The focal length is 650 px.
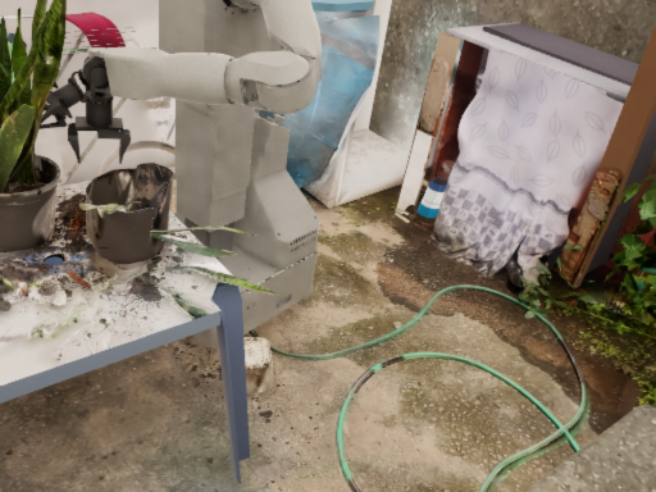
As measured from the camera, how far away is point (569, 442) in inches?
80.22

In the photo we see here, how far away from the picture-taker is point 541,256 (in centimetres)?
258.1

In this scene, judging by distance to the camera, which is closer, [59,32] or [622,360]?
[59,32]

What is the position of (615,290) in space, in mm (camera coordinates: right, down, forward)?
(1124, 173, 2553)

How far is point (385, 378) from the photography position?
2.15 metres

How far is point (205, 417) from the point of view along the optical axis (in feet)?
6.26

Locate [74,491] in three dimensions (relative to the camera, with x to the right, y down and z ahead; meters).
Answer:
(-0.640, 0.620, 1.651)

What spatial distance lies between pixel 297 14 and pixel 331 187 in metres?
1.62

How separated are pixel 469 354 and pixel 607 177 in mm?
802

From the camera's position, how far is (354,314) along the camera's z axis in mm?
2429

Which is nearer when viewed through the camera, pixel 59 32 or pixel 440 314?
pixel 59 32

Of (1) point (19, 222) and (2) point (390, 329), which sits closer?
(1) point (19, 222)

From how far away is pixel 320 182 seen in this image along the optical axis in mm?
2957

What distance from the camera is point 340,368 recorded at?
2165mm

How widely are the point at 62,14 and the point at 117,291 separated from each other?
567mm

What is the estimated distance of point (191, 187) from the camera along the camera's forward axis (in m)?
2.02

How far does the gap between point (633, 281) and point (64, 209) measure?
2.01 metres

